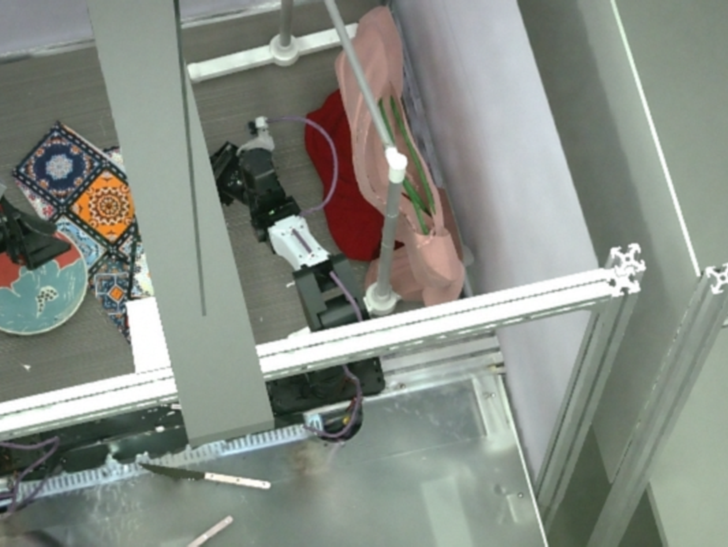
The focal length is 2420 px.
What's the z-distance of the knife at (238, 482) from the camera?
13.8 feet.
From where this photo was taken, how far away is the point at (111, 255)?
14.3 feet.
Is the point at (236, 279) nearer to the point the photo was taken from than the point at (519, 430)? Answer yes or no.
Yes.
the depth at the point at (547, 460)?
13.4 feet.
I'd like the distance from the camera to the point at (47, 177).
14.5 feet.
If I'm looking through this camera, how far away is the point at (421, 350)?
14.2 feet.
